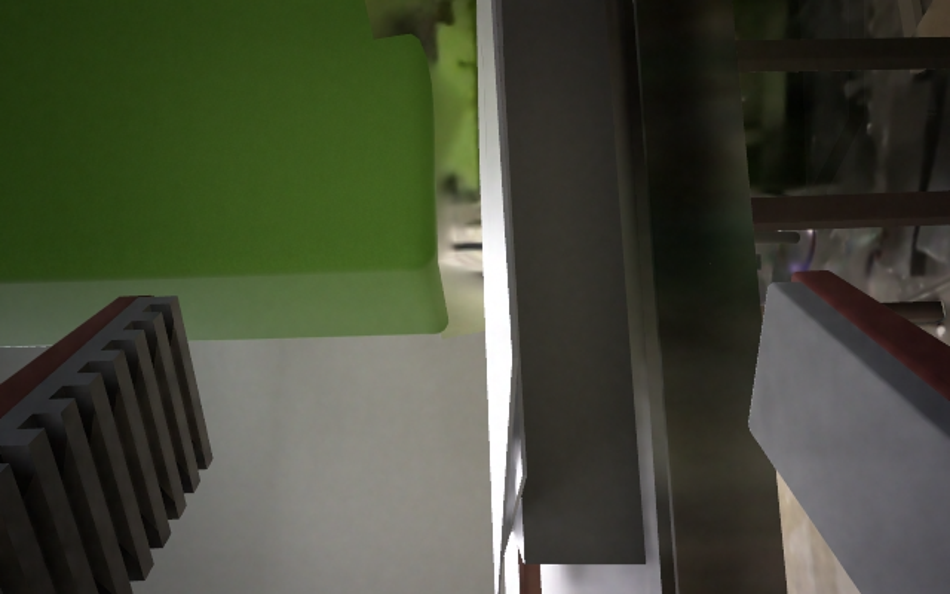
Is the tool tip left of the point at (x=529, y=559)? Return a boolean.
True

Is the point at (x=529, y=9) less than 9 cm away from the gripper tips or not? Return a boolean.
False

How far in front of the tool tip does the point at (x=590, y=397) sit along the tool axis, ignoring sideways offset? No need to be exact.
Around 7 cm.

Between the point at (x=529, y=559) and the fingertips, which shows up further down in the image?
The point at (x=529, y=559).

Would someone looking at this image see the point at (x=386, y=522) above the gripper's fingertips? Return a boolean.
False.

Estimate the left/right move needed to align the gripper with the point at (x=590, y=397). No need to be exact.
Right by 3 cm.

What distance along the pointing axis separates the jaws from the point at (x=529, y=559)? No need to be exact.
Around 5 cm.

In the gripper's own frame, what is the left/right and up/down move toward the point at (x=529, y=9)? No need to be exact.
Right by 2 cm, then up by 4 cm.

